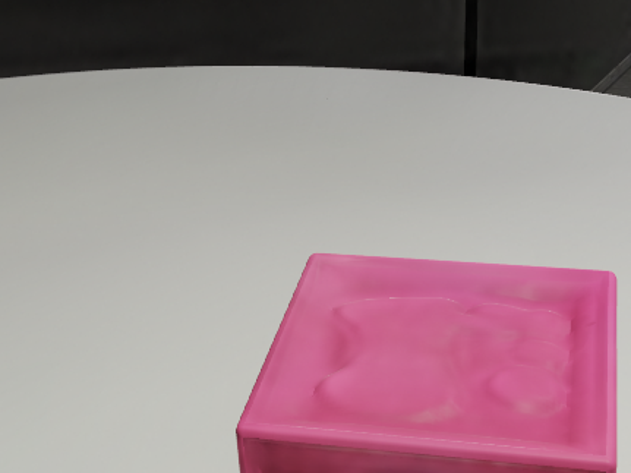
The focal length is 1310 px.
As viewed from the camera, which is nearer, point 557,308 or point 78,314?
point 557,308

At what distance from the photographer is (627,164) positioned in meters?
0.660

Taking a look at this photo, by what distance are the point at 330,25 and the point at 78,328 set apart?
1.192m

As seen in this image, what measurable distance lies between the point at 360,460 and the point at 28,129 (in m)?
0.560

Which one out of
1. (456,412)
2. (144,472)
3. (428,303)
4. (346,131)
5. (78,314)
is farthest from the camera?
(346,131)

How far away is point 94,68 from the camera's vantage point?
4.142ft

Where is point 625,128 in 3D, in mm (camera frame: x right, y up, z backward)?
(165, 58, -702)

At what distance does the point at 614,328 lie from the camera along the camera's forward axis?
21.1 centimetres

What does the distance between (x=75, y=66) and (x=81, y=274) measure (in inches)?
27.63

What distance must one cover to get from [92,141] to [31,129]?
4.1 cm

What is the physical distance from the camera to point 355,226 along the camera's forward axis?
1.986 feet

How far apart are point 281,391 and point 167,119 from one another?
0.539 meters

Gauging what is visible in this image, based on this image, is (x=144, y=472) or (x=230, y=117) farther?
(x=230, y=117)

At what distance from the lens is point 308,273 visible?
9.04 inches

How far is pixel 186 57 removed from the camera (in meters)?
1.400

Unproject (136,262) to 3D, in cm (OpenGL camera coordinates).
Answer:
(-7.9, -1.2, -57.8)

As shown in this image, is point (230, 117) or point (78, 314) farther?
point (230, 117)

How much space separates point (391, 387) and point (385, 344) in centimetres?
1.2

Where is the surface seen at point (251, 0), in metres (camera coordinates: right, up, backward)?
(-0.074, 0.270, -1.492)

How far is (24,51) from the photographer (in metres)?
1.167

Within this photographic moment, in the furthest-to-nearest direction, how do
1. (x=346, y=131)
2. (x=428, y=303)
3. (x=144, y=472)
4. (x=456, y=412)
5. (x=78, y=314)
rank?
(x=346, y=131) > (x=78, y=314) > (x=144, y=472) > (x=428, y=303) > (x=456, y=412)

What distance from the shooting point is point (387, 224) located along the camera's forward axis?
0.606 metres

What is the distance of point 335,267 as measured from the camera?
23.4 cm
